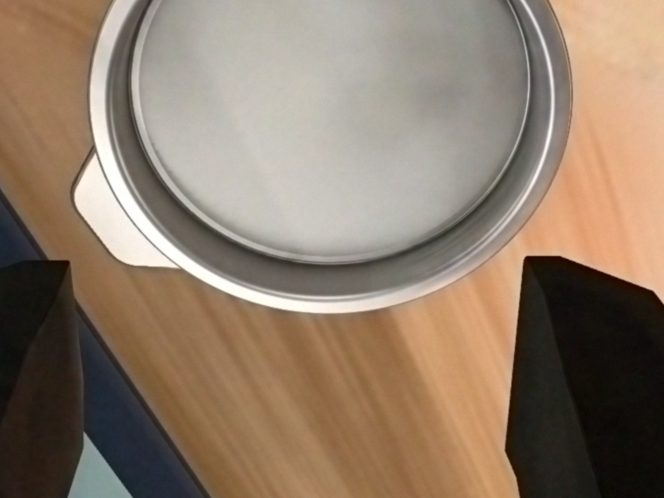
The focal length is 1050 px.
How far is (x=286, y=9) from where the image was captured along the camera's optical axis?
134 mm

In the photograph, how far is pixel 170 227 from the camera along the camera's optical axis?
0.14m

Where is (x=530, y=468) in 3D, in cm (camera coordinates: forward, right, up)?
(11.0, 2.1, -2.3)

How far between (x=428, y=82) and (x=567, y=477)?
0.06 meters

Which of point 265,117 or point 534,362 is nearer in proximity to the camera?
point 534,362

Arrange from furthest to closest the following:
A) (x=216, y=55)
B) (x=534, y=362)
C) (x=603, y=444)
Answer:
(x=216, y=55), (x=534, y=362), (x=603, y=444)

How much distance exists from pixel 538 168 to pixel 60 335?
6.7cm

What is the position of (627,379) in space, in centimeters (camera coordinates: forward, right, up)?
(9.3, 2.6, -1.1)

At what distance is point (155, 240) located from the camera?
145 millimetres

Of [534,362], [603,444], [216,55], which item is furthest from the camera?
[216,55]

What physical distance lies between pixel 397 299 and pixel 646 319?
5.4cm

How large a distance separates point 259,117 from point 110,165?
0.02 meters

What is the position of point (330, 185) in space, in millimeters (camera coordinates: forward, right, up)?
(148, 0, 9)

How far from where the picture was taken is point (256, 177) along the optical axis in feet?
0.48

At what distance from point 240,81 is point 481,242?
40 millimetres

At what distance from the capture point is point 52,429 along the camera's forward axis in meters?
0.10

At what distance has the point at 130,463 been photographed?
0.20 metres

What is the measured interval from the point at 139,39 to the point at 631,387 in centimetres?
7.8

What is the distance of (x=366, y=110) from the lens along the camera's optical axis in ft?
0.47

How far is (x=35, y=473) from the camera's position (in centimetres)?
9.9

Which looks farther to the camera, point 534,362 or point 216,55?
point 216,55

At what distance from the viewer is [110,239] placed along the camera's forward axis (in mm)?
146
